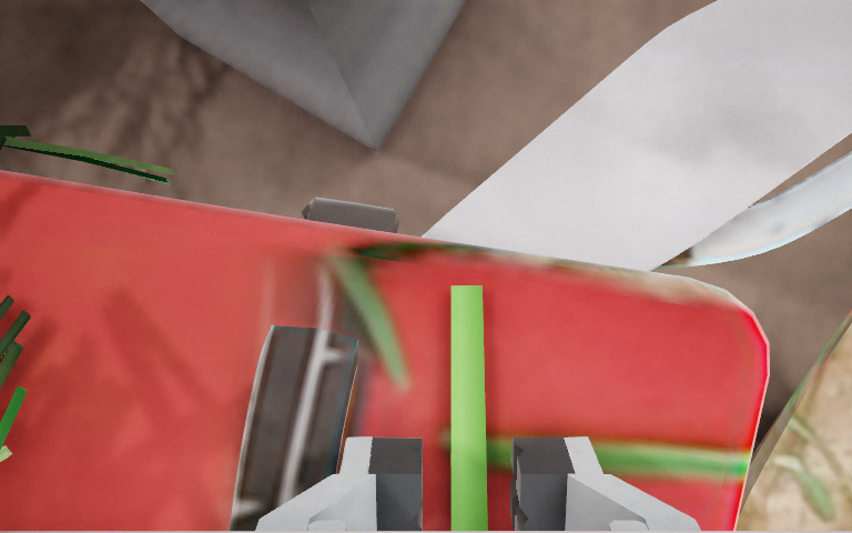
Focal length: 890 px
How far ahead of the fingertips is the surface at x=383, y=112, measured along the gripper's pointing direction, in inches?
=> 12.6 in.
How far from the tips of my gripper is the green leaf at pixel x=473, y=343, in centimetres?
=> 2.4 cm.
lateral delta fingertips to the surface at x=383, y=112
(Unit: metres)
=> Left 0.031 m.
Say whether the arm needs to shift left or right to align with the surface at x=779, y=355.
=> Right.
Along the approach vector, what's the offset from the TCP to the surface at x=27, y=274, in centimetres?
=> 1.6 cm.
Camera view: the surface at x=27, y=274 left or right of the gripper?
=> Left.
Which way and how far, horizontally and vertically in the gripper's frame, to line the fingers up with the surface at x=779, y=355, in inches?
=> Right 8.3 in; down 4.6 in.
